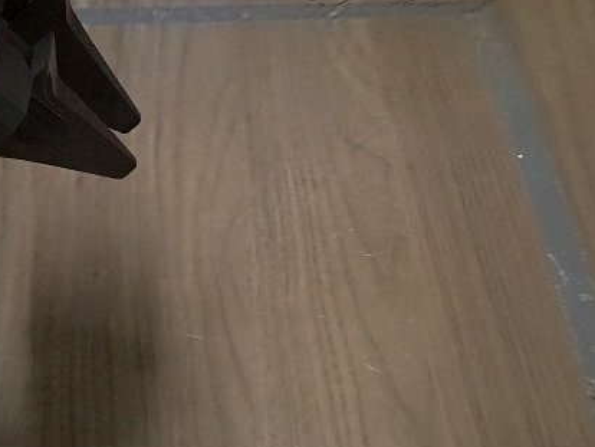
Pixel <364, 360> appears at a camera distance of 75.0 centimetres.
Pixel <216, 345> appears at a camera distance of 75.6 centimetres.
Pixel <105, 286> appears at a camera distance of 78.9 centimetres.
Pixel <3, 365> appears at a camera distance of 74.3 centimetres.
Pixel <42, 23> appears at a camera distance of 68.7 centimetres.
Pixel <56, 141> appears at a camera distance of 66.3 centimetres.
